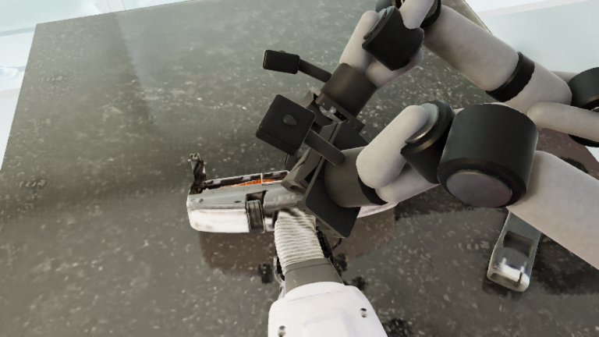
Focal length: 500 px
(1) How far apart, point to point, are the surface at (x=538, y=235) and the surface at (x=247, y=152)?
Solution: 40 cm
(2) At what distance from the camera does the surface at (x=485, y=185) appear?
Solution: 36 cm
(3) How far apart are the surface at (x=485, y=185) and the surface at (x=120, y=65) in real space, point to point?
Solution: 73 cm
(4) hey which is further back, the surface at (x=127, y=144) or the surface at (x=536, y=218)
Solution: the surface at (x=127, y=144)
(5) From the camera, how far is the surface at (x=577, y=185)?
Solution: 37 cm
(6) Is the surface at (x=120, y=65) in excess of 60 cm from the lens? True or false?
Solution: true
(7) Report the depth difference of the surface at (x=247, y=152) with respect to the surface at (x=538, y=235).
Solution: 14 cm
